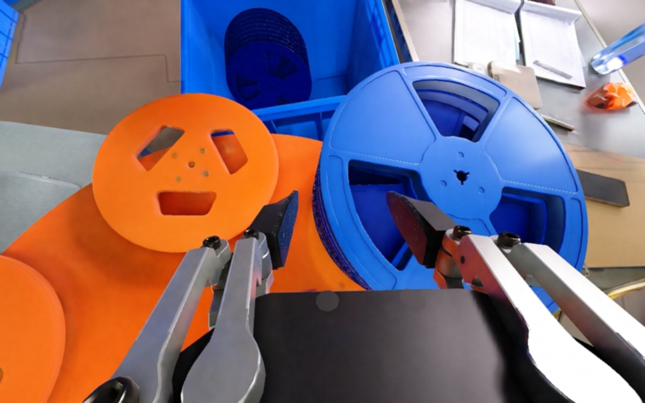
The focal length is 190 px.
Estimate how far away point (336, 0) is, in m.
0.652
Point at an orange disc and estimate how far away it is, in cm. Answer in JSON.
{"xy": [238, 197], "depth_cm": 30.7}
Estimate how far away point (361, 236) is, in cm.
18.7
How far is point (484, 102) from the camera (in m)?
0.270
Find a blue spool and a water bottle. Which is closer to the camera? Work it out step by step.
Blue spool: pixel (521, 147), depth ≈ 23.9 cm
Water bottle: pixel (623, 50), depth ≈ 57.5 cm
Compare the depths: 23.9 < 57.5
Closer to the camera: blue spool
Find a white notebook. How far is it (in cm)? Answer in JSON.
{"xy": [541, 23], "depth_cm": 63.8}
